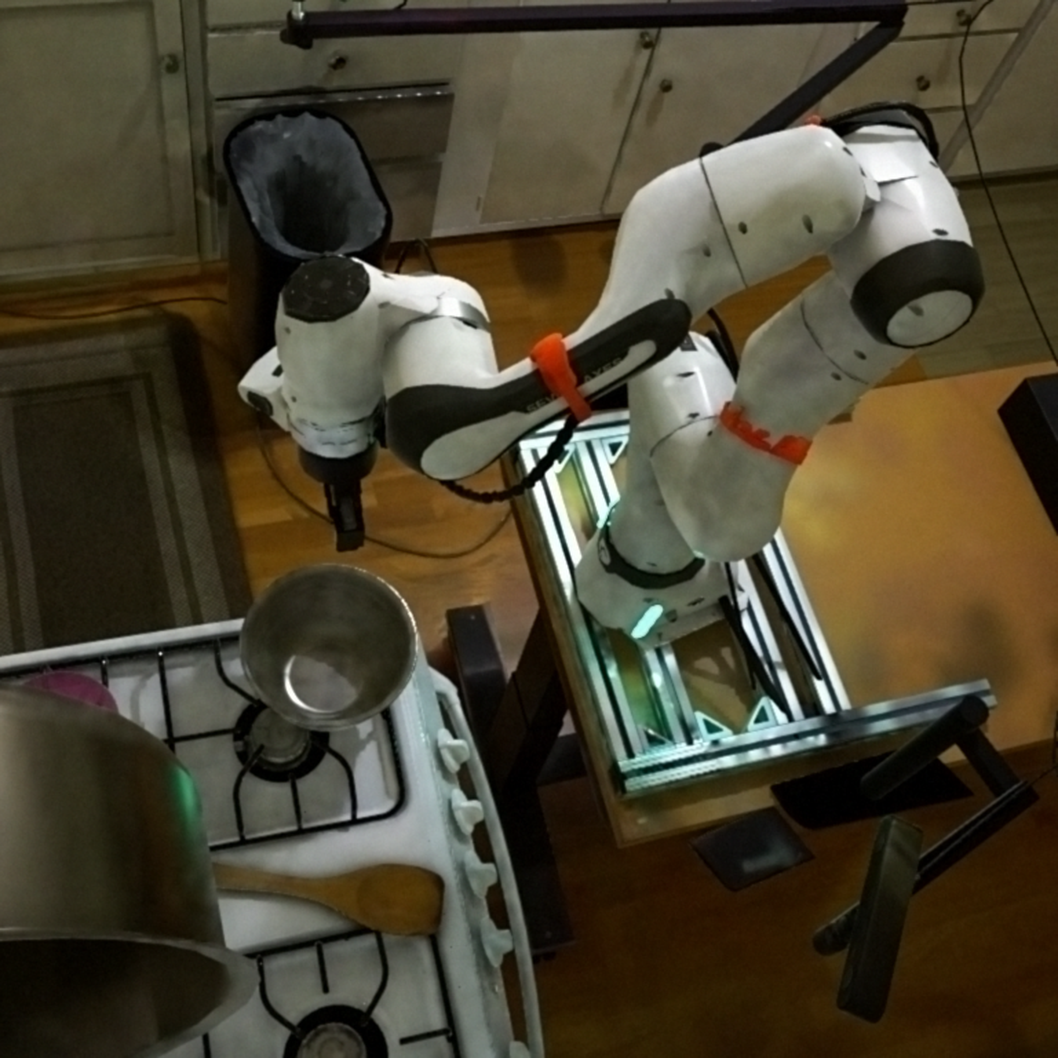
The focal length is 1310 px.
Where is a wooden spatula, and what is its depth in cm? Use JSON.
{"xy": [411, 890], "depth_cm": 133.0}
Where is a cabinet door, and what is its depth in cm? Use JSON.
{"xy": [548, 130], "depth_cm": 267.4}
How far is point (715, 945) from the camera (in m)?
2.292
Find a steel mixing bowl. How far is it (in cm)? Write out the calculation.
Pixel: (336, 659)
Edge pixels: (268, 706), (389, 584)
Span in the image = √((389 − 268)² + (706 − 584)²) = 172 px
Actual span ≈ 17.7 cm
Depth = focal length × actual span ÷ span in the image = 1310 × 17.7 ÷ 172 = 134.8 cm
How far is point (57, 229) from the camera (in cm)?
253.4
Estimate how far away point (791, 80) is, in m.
2.724
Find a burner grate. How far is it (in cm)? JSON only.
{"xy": [342, 936], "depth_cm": 130.1}
